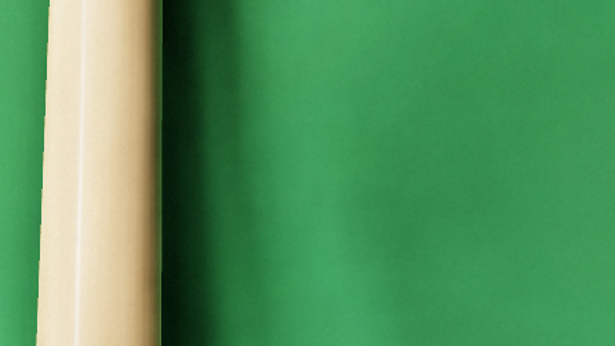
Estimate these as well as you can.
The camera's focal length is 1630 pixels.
Depth reading at point (439,75)? Answer in cm. Spell it out.
Answer:
nineteen centimetres
Depth reading at point (57,141)? Answer in cm. Spell it out.
Answer:
seventeen centimetres
Depth reading at point (572,167)? Answer in cm. Spell it out.
Answer:
nineteen centimetres
Depth reading at point (77,43)? Answer in cm. Spell it out.
Answer:
seventeen centimetres
Depth reading at point (312,210)? Answer in cm. Spell it out.
Answer:
nineteen centimetres
Depth reading at point (266,339)? Answer in cm. Spell it out.
Answer:
nineteen centimetres
